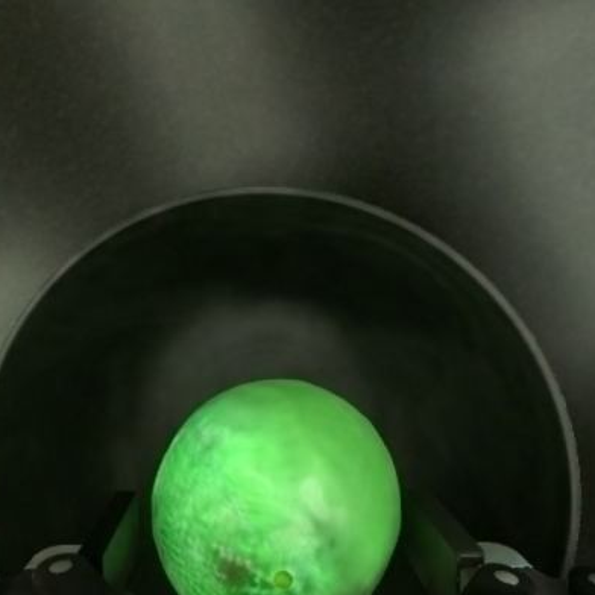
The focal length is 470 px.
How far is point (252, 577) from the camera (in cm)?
11.8
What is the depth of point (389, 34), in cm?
18.5
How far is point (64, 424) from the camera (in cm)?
17.2
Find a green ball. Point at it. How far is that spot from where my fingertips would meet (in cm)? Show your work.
Where the fingertips would meet: pixel (271, 502), depth ≈ 16.6 cm
Green ball: pixel (304, 474), depth ≈ 12.1 cm
Forward = object depth - fingertip depth = 12.1 - 16.6 = -4.5 cm
Right of the fingertips ≈ 0.6 cm
Down from the fingertips ≈ -2.3 cm
Total distance = √(forward² + right² + down²) = √((-4.5)² + 0.6² + (-2.3)²) = 5.1 cm
